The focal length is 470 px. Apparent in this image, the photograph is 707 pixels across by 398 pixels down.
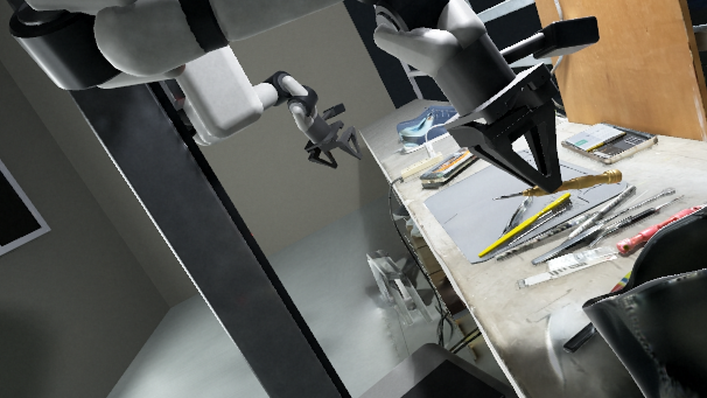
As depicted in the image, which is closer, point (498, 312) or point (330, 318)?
point (498, 312)

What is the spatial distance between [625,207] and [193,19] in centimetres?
52.2

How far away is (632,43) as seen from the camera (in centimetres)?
68.3

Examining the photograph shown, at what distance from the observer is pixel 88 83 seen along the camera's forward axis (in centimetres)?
42.8

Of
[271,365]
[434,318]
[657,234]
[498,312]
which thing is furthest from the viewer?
[434,318]

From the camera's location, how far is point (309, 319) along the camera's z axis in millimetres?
2155

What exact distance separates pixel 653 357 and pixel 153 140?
65.0 cm

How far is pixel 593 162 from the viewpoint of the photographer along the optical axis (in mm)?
735

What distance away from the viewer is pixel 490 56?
38.3 centimetres

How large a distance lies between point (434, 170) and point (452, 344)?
674 mm

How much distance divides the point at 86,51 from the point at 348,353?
1499mm

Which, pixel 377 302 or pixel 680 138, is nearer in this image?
pixel 680 138

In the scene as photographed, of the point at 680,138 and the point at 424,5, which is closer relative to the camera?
the point at 424,5

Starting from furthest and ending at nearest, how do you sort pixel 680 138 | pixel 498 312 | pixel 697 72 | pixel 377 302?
pixel 377 302
pixel 680 138
pixel 697 72
pixel 498 312

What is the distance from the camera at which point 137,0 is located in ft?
1.249

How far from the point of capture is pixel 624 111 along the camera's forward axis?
76.8cm

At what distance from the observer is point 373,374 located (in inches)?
60.11

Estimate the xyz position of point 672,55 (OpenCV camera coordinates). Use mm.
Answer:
(417, -188, 615)

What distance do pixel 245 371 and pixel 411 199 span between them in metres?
1.339

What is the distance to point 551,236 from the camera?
587 mm

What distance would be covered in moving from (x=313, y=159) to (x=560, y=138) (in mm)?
558

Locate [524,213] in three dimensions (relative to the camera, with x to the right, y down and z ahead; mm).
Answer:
(251, 21, 691)

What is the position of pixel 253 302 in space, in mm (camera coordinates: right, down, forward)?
(-160, 166, 755)
